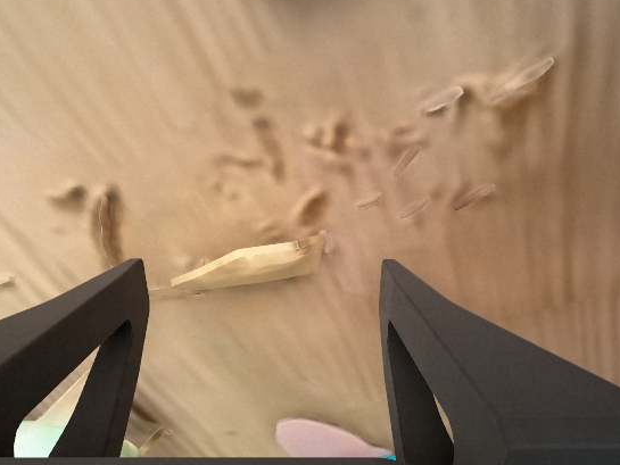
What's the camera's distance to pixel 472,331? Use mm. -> Roughly 92mm from the viewpoint.
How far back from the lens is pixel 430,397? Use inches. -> Its depth is about 4.8in.
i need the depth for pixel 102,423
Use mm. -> Somewhere near 120mm.
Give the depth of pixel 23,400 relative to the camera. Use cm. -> Estimated at 8.5cm.
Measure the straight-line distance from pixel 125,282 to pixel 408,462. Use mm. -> Close to 64mm.
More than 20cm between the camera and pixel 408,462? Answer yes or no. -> no
